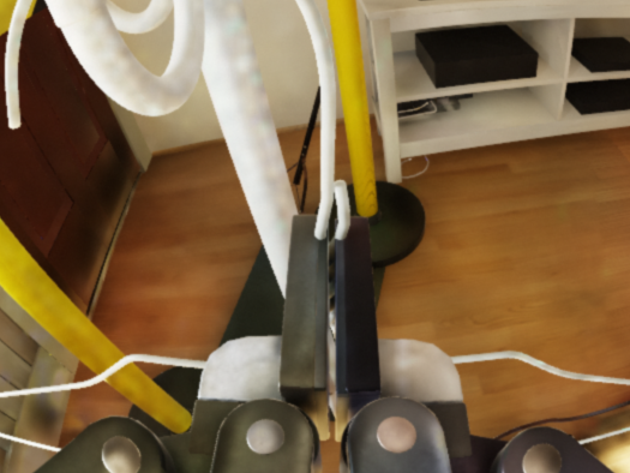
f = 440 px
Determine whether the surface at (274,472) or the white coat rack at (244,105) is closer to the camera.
The surface at (274,472).
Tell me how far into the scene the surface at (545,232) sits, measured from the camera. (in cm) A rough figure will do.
Approx. 124 cm.
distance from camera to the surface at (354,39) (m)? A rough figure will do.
Approx. 0.92 m.
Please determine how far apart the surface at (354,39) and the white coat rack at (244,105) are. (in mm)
Approx. 735 mm.
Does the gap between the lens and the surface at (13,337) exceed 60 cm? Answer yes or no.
Yes.
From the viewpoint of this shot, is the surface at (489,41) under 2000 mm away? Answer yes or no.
Yes.
